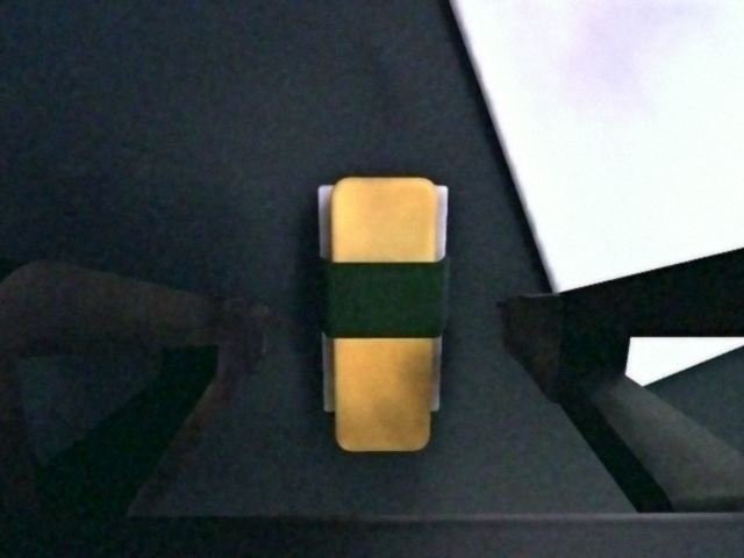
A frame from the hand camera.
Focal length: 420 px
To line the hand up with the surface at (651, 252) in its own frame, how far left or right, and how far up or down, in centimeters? The gripper should go 8.8 cm right and 1.4 cm up.
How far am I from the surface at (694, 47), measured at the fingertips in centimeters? Around 12.0 cm, I'd say.
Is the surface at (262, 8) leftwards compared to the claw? Yes
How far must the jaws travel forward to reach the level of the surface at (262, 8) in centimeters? Around 2.6 cm forward.
